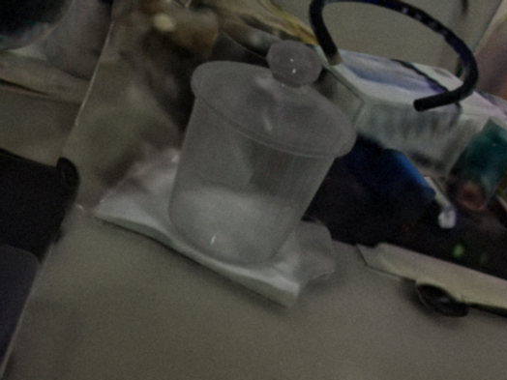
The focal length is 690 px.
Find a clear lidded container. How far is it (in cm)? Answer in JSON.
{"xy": [292, 118], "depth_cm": 32.4}
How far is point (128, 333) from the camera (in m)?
0.287
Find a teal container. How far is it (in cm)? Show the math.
Position in the image: (487, 159)
Endpoints: (463, 149), (504, 174)
Size in the image = √((504 − 463)² + (174 − 149)²) = 48 px
Actual size ≈ 3.4 cm
Distance = focal length × actual size / size in the image = 690 × 3.4 / 48 = 48.9 cm
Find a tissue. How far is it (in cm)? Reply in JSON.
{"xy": [309, 248], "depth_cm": 39.5}
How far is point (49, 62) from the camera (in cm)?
48.5
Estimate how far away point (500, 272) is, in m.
0.502
